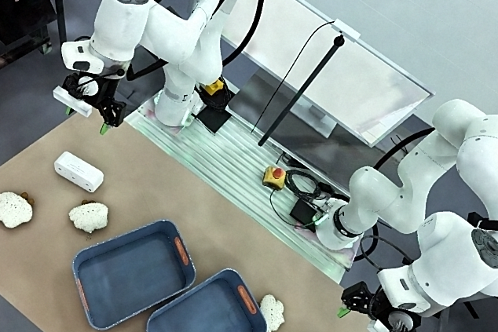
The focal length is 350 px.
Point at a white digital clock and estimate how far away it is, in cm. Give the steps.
Location: (69, 165)
Edges: (57, 159), (100, 184)
Size in the image = sqrt((100 - 57)^2 + (184 - 159)^2) = 50 px
Real size: about 14.0 cm
Distance = focal length * real size / size in the image = 350 * 14.0 / 50 = 98.0 cm
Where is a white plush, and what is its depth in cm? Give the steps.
Location: (14, 216)
Edges: (13, 193), (13, 227)
Size in the image = 227 - 193 = 34 px
Real size: about 9.6 cm
Distance = focal length * real size / size in the image = 350 * 9.6 / 34 = 98.8 cm
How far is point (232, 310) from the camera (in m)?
0.99
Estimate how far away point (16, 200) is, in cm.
95.3
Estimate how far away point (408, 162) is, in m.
1.06
